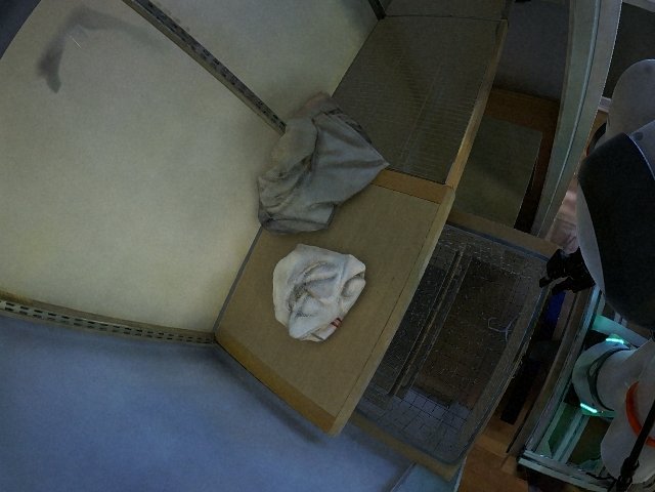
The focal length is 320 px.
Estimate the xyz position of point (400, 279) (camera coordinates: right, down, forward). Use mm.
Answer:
(150, 68, 644)

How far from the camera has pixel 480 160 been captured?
1151mm

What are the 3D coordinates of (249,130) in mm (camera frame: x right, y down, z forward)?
(-195, -287, 747)

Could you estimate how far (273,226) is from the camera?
31.59 inches

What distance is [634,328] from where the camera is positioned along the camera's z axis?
497 millimetres

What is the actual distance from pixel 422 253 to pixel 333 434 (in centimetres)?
43.0

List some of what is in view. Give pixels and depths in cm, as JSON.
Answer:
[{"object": "grey cloth", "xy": [316, 140], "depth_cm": 73.1}, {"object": "white cloth towel", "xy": [319, 284], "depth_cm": 66.5}]

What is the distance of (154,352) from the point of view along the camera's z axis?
679mm

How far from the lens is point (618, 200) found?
102 mm

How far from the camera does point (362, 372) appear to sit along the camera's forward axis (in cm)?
62.4

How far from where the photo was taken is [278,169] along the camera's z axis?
29.28 inches

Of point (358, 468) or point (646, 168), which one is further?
point (358, 468)

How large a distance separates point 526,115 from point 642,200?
197.7cm

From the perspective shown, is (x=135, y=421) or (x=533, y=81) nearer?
(x=135, y=421)

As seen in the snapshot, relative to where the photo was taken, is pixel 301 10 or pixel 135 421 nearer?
pixel 135 421

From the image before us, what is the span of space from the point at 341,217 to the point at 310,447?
0.536m

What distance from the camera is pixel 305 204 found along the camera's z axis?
75.3 centimetres

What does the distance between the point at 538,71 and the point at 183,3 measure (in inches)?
71.58
